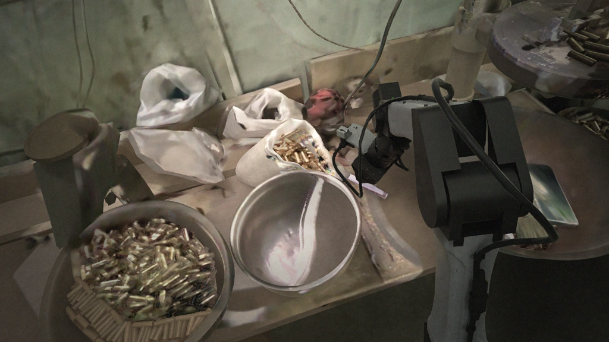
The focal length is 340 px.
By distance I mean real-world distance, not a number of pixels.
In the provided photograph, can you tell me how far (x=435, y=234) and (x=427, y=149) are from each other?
4.40 inches

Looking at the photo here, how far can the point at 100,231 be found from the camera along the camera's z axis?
0.630 m

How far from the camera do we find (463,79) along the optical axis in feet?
2.388

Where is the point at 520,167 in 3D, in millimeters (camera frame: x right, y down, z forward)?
(204, -4, 319)

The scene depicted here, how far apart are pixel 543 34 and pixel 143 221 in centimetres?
72.4

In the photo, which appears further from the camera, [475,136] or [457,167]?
[475,136]

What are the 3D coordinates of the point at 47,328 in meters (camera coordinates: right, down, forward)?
(-0.394, 0.241, 0.518)

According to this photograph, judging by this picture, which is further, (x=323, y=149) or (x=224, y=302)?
(x=323, y=149)

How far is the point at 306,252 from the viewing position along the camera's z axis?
2.361 feet

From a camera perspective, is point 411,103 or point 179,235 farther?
point 179,235

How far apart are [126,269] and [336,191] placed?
0.415 meters

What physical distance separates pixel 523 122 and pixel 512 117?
1.594ft

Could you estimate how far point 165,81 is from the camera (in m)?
0.815

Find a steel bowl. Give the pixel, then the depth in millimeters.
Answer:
[285, 235], 746 millimeters

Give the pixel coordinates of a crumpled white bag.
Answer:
(173, 152)

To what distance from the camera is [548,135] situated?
71.5cm

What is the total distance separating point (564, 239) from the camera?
615 mm

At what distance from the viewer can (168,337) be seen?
52.0 cm

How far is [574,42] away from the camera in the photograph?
441 millimetres
